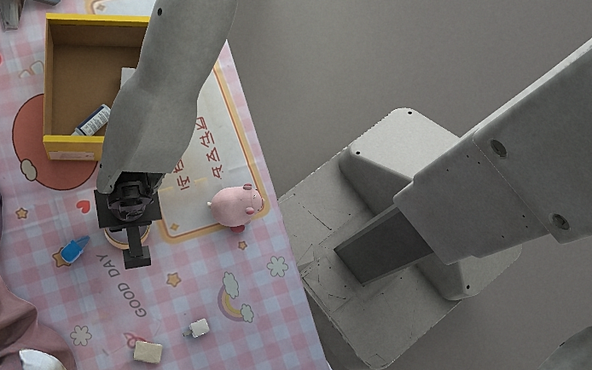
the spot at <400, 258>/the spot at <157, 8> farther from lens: the spot at <400, 258>
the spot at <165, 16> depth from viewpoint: 986 mm
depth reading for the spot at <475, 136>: 1021 mm
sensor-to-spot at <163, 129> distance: 1049 mm
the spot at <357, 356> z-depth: 1929 mm
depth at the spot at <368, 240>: 1753 mm
